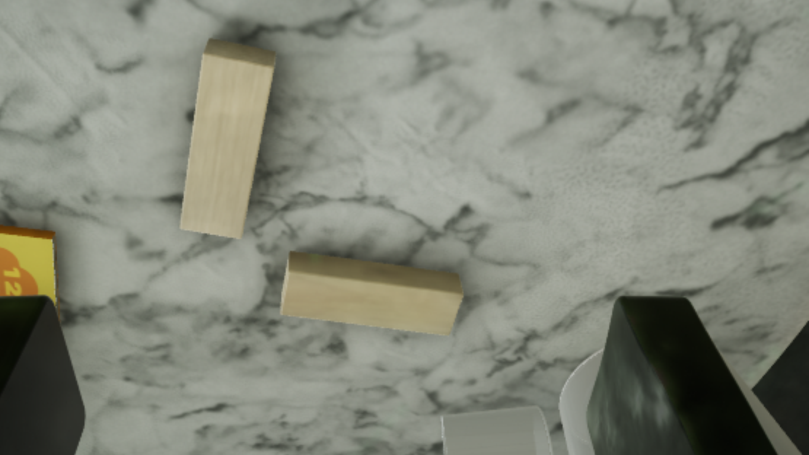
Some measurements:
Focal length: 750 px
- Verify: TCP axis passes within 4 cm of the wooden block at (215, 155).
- Nope
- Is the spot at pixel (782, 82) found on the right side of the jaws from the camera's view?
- Yep
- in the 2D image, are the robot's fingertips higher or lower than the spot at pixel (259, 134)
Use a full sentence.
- In the 2D image, the robot's fingertips appear lower than the spot at pixel (259, 134).
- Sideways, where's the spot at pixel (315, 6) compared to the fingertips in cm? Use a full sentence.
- Measured sideways from the fingers, the position of the spot at pixel (315, 6) is 0.9 cm to the left.
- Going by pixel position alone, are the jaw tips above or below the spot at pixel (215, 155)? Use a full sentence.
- In the image, the jaw tips are below the spot at pixel (215, 155).
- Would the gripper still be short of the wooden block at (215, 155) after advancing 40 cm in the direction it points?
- Nope
